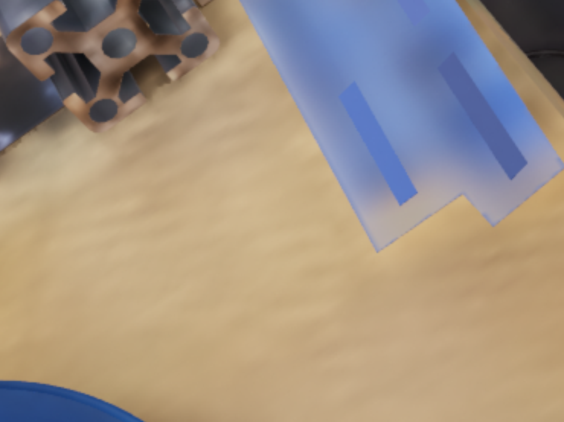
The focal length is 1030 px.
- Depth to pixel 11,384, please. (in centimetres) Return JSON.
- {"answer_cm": 20.7}
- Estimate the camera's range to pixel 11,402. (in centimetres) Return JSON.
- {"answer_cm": 21.0}
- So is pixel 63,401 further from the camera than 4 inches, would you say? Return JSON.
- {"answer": true}
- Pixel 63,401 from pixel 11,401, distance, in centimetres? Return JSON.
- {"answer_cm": 1.5}
